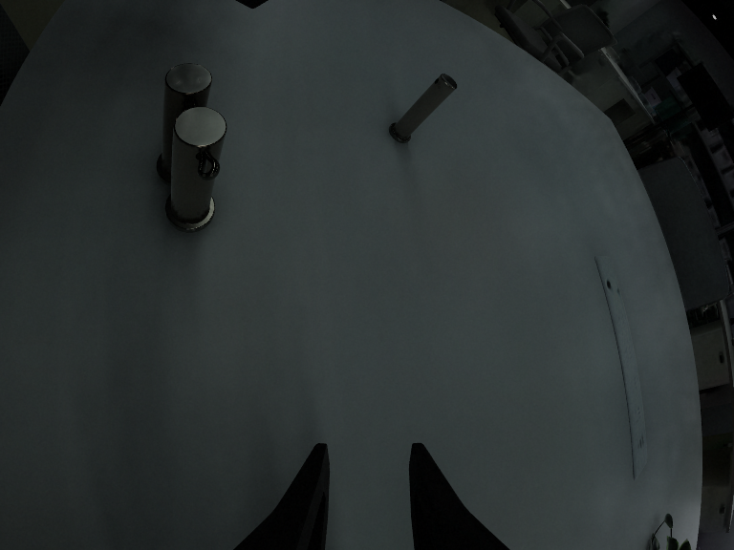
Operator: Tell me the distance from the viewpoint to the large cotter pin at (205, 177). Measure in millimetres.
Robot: 110 mm
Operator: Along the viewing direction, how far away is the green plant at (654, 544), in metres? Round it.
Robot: 0.29 m
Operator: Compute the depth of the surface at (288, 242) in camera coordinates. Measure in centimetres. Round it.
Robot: 19 cm
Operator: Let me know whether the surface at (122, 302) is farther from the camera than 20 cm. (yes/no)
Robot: no
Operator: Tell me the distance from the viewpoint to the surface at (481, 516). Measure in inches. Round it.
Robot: 7 in
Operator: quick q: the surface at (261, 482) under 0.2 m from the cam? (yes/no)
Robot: yes
